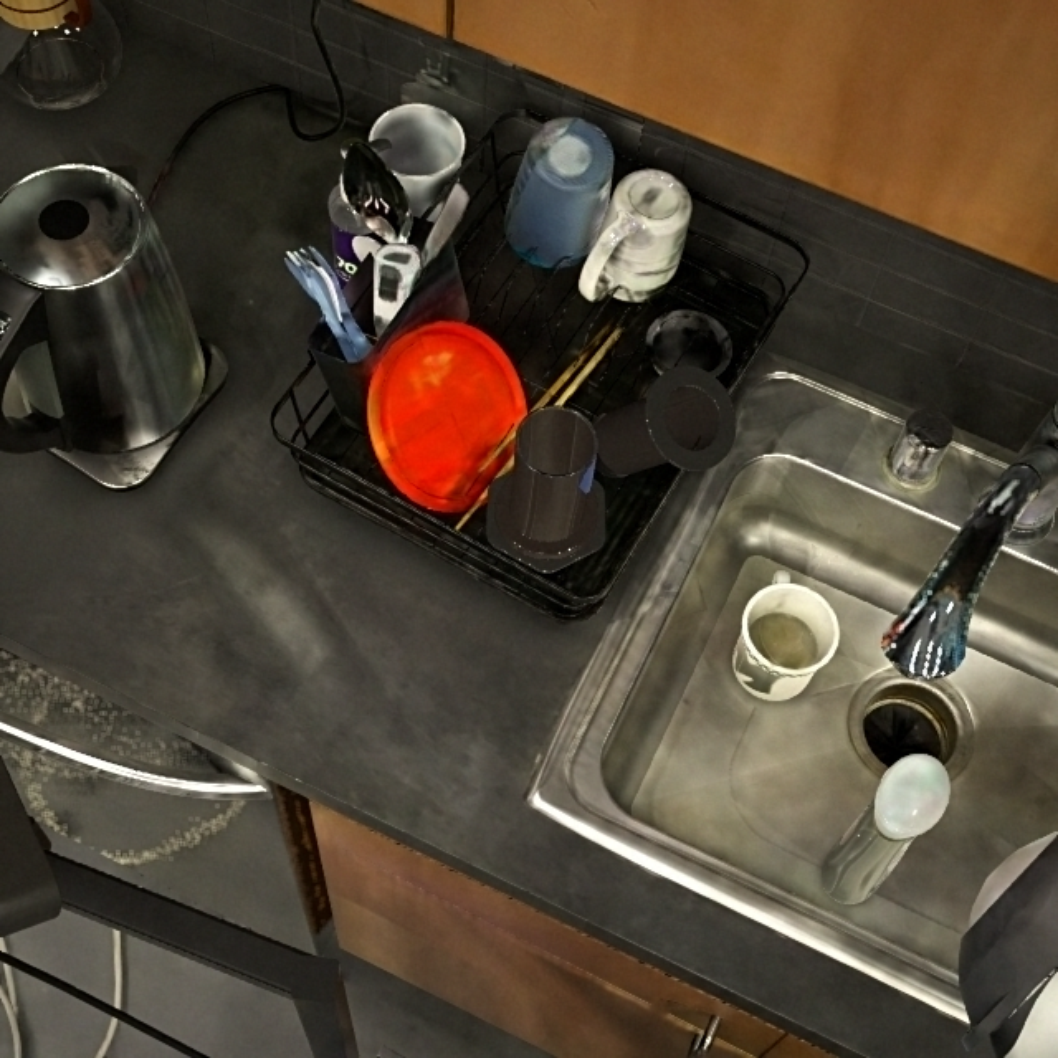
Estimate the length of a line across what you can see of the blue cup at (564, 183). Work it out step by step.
Real size ≈ 14.1 cm
Opposite edges: (537, 266), (585, 120)
Size in the image = √((585 − 537)² + (266 − 120)²) = 154 px
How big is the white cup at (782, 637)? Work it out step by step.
Real size ≈ 11.1 cm
Opposite edges: (741, 684), (820, 595)
Size in the image = √((820 − 741)² + (684 − 595)²) = 119 px
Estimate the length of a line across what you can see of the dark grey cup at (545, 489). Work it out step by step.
Real size ≈ 9.6 cm
Opposite edges: (488, 489), (603, 489)
Size in the image = 603 − 488 = 115 px
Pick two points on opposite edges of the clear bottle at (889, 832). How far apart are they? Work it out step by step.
Real size ≈ 4.4 cm
Opposite edges: (864, 810), (907, 848)
Size in the image = √((907 − 864)² + (848 − 810)²) = 57 px
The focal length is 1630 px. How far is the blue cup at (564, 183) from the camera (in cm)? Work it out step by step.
Distance from the camera = focal length × real size ÷ size in the image = 1630 × 14.1 ÷ 154 = 149.2 cm
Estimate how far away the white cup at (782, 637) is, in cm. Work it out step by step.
Distance from the camera = focal length × real size ÷ size in the image = 1630 × 11.1 ÷ 119 = 152.0 cm
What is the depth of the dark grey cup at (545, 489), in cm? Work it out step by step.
Distance from the camera = focal length × real size ÷ size in the image = 1630 × 9.6 ÷ 115 = 136.1 cm
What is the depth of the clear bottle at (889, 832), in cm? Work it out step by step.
Distance from the camera = focal length × real size ÷ size in the image = 1630 × 4.4 ÷ 57 = 125.8 cm
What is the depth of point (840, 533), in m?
1.52
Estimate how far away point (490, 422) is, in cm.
137.4
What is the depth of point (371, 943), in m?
1.84
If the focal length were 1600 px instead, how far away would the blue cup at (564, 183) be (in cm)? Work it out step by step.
Distance from the camera = focal length × real size ÷ size in the image = 1600 × 14.1 ÷ 154 = 146.5 cm
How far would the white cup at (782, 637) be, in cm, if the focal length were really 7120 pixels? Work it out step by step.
Distance from the camera = focal length × real size ÷ size in the image = 7120 × 11.1 ÷ 119 = 664.1 cm
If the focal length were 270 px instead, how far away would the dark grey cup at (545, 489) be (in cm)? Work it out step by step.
Distance from the camera = focal length × real size ÷ size in the image = 270 × 9.6 ÷ 115 = 22.5 cm
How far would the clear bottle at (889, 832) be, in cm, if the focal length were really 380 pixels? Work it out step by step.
Distance from the camera = focal length × real size ÷ size in the image = 380 × 4.4 ÷ 57 = 29.3 cm
